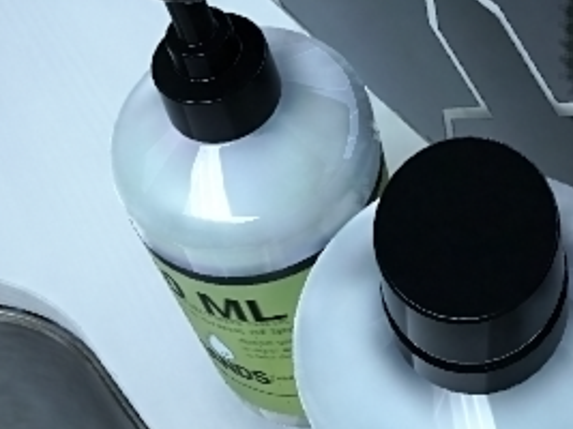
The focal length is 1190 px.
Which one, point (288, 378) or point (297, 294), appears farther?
point (288, 378)

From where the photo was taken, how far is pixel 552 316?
165mm

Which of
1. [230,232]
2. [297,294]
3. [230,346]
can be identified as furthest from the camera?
[230,346]

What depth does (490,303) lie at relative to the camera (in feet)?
0.509

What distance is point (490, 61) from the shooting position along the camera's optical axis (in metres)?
0.329

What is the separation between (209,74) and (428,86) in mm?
137

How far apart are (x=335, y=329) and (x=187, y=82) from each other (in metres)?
0.097

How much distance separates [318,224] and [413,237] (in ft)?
0.382

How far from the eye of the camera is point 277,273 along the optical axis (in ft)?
0.938

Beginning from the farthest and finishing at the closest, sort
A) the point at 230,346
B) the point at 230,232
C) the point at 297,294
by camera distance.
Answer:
1. the point at 230,346
2. the point at 297,294
3. the point at 230,232

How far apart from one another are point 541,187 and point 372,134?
128mm

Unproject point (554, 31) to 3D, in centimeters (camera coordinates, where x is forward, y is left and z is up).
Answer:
(28.7, -6.6, 4.5)

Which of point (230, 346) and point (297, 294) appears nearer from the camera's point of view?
point (297, 294)

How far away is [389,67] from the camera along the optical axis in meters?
0.402

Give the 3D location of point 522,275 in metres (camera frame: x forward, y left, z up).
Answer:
(0.156, -0.031, -0.008)

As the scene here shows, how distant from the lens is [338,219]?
28.2cm

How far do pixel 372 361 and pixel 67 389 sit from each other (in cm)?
31.4

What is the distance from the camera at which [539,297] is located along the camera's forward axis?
15.7 cm

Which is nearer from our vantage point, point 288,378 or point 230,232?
point 230,232

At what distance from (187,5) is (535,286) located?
0.395 feet

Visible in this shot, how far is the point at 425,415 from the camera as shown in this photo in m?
0.173

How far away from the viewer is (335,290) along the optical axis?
189 mm

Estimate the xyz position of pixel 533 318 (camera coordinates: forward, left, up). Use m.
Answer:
(0.159, -0.033, -0.014)
